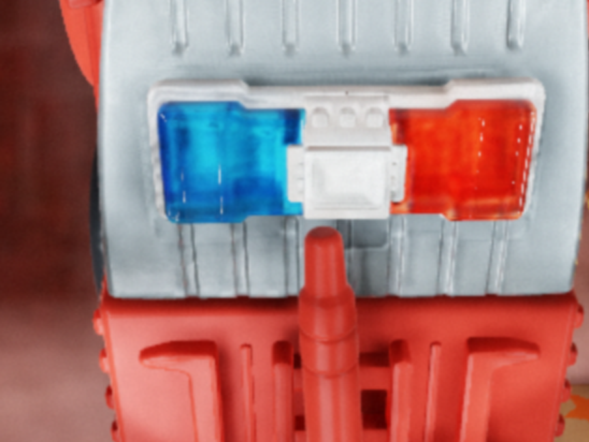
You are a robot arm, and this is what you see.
The camera sees the red toy vehicle at (262, 55) at a depth of 7 cm.
The estimated distance from the red toy vehicle at (262, 55) to the point at (0, 353) is 12 cm.
The estimated depth of the point at (0, 353) from the camera is 17 cm.
The distance between the camera and the point at (468, 231) comes out to 8 cm.
From where the picture was taken, the point at (546, 259) is about 8 cm away.
